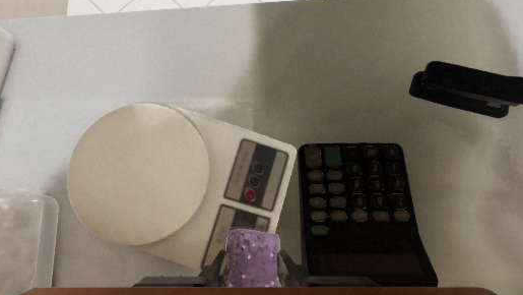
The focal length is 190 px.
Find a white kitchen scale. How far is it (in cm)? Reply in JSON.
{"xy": [169, 212], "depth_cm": 18.9}
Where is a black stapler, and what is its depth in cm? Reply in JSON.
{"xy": [514, 92], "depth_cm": 19.8}
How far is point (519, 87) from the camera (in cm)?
19.7
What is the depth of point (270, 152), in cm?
20.8
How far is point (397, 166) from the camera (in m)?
0.21
